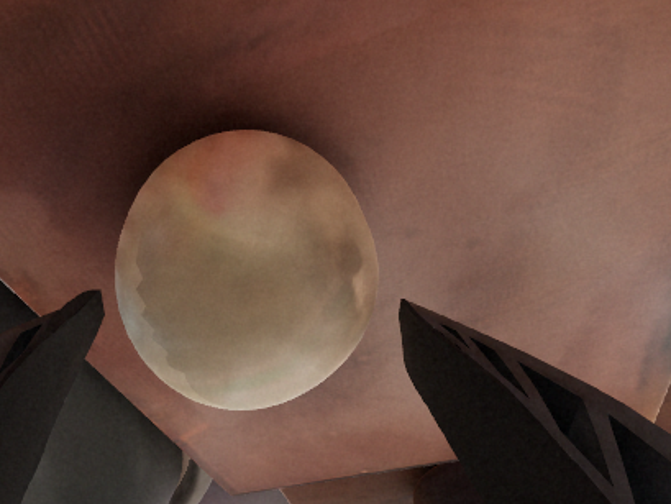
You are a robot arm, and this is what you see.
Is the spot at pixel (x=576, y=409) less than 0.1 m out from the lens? yes
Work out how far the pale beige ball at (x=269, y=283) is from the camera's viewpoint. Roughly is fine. 8 cm
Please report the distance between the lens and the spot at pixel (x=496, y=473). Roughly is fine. 8 cm
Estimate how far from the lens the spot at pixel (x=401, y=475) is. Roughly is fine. 37 cm
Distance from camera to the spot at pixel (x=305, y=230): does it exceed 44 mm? yes
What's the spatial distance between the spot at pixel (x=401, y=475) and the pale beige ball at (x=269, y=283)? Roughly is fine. 35 cm
